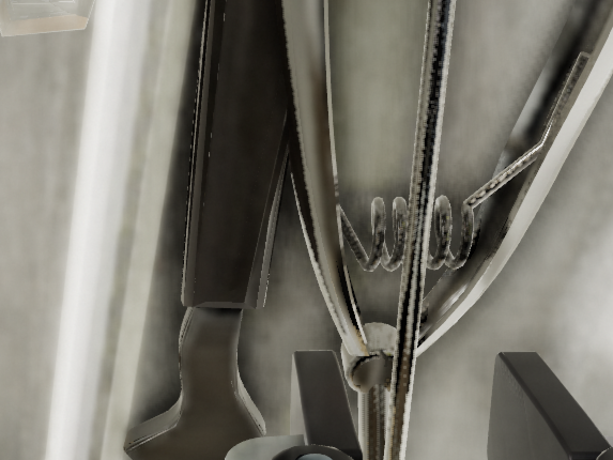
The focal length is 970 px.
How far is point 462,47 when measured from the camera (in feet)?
0.527

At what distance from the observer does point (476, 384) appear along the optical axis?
0.646 feet

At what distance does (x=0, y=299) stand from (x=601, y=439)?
0.351ft

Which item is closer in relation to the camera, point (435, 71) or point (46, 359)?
point (435, 71)

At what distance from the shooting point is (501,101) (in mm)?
166

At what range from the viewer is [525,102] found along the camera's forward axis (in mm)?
167

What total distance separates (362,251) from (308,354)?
0.020 m

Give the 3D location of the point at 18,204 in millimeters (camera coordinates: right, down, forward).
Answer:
(-51, -4, 168)

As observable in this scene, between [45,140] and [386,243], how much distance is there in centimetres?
6.4

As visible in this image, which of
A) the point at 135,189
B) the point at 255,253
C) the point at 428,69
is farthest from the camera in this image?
the point at 255,253

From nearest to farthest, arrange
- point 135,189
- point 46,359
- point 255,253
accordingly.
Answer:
point 135,189 → point 255,253 → point 46,359

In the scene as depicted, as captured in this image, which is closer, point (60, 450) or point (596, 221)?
point (60, 450)

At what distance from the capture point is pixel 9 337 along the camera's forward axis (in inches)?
7.15

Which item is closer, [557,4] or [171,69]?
[171,69]

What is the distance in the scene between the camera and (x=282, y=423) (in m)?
0.198

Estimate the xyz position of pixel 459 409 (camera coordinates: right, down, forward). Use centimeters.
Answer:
(3.1, 3.7, 20.0)

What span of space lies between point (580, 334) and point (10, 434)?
11.4 cm

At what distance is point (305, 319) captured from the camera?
0.608ft

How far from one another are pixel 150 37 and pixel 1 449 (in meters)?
0.117

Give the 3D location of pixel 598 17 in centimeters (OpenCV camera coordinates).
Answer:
(4.5, -3.3, 15.0)

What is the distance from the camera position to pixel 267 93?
14.5cm

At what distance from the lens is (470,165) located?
172 millimetres

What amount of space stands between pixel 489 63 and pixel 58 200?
7.7cm
